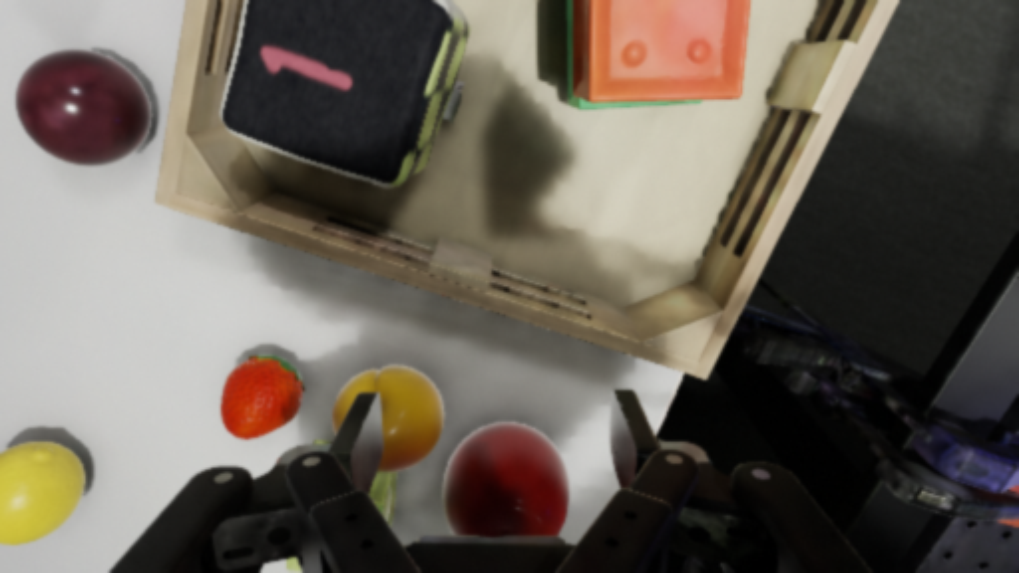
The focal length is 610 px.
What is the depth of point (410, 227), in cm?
33.6
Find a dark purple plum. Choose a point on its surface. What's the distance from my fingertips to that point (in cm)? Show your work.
Where the fingertips would meet: at (497, 406), depth ≈ 19.8 cm
Dark purple plum: at (102, 128), depth ≈ 28.2 cm
Ahead = object depth - fingertip depth = 28.2 - 19.8 = 8.4 cm
Right of the fingertips ≈ -18.5 cm
Down from the fingertips ≈ -11.3 cm
Distance = √(ahead² + right² + down²) = √(8.4² + (-18.5)² + (-11.3)²) = 23.2 cm
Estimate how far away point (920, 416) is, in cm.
35.0
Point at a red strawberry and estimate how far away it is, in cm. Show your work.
Pixel: (265, 382)
Edges: (243, 362), (276, 428)
Apparent size = √((276 - 243)² + (428 - 362)²) = 74 px
Actual size ≈ 4.1 cm
Distance from the camera = focal length · actual size / apparent size = 610 · 4.1 / 74 = 33.8 cm
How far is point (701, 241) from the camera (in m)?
0.339
